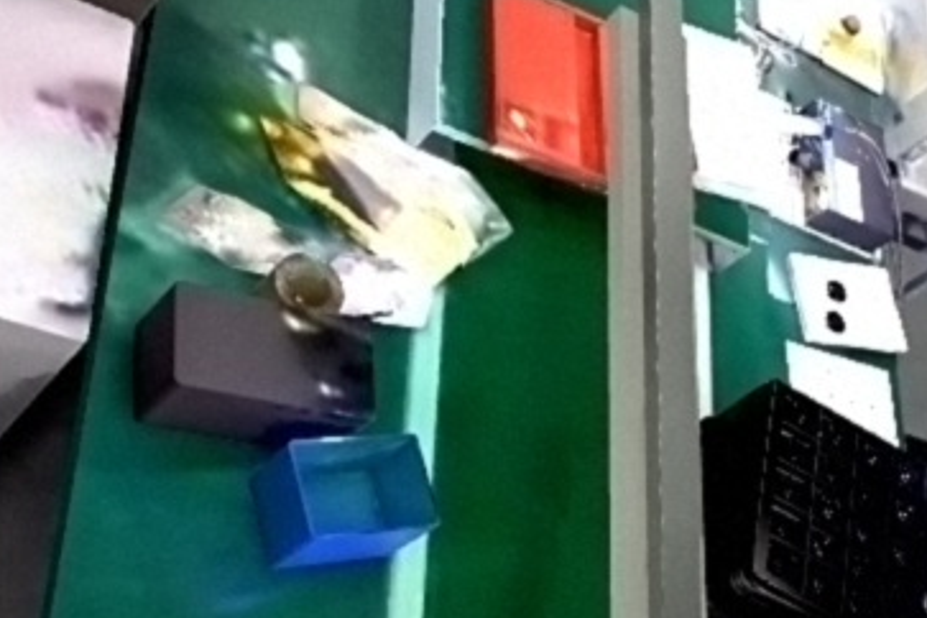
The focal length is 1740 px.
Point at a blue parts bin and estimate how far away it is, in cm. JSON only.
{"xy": [386, 514], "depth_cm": 222.1}
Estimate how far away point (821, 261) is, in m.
2.977
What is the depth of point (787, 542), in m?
2.400
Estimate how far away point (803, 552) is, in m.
2.410
